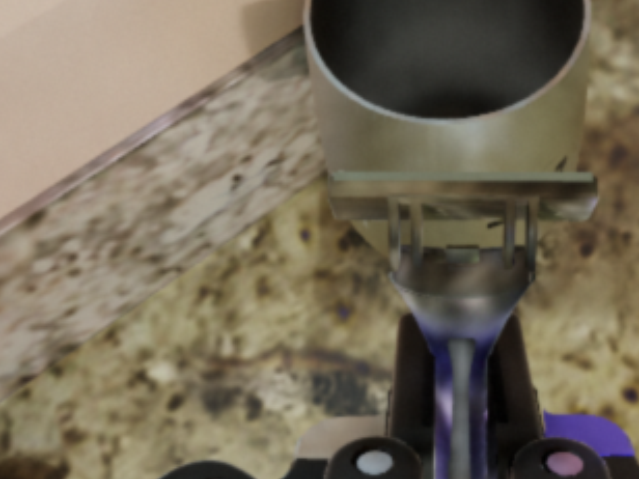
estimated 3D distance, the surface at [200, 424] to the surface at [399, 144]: 13 centimeters
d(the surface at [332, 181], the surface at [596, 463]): 5 centimeters
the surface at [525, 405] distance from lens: 11 centimeters
